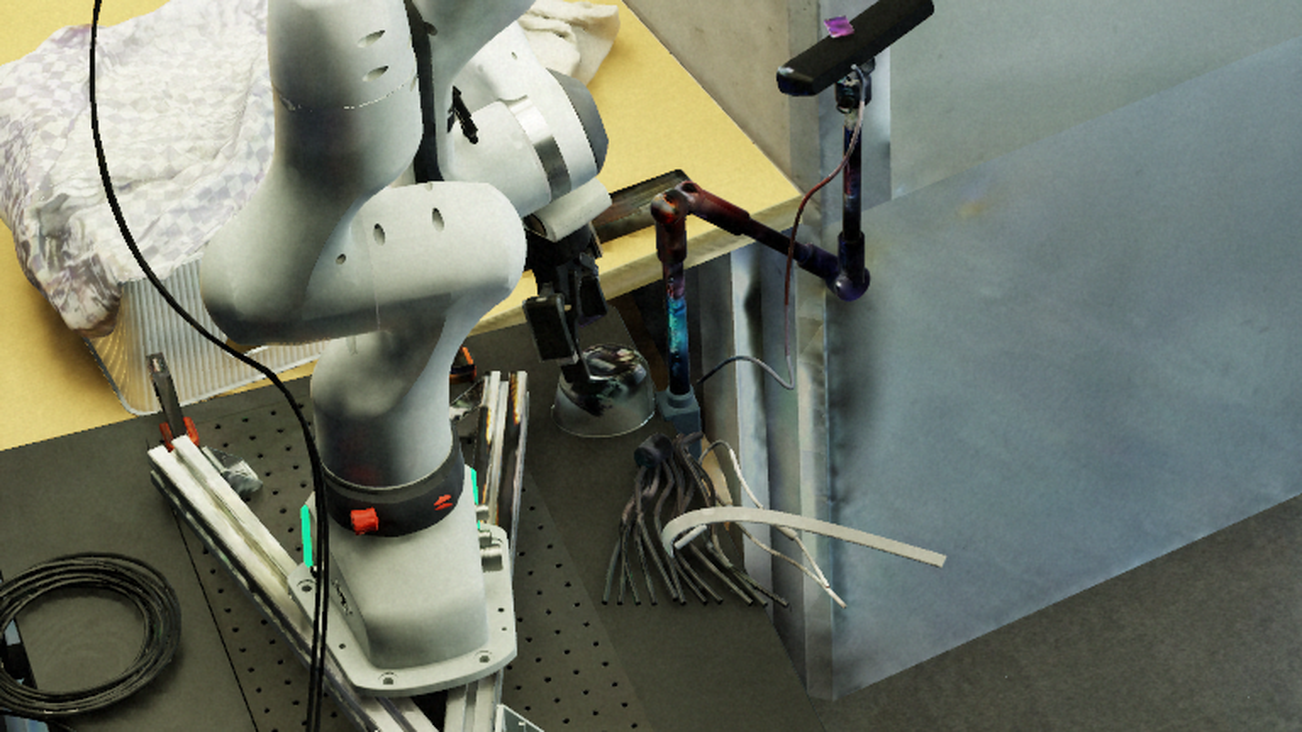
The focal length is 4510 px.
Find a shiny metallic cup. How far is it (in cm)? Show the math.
Pixel: (626, 378)
Endpoints: (558, 391), (652, 391)
Size in the image = 652 − 558 = 94 px
Actual size ≈ 8.4 cm
Depth = focal length × actual size / size in the image = 4510 × 8.4 / 94 = 403.0 cm
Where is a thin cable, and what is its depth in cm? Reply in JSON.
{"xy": [823, 583], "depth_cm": 381.7}
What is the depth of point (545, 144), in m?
3.700
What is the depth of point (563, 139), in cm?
370.4
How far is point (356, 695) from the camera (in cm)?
369.8
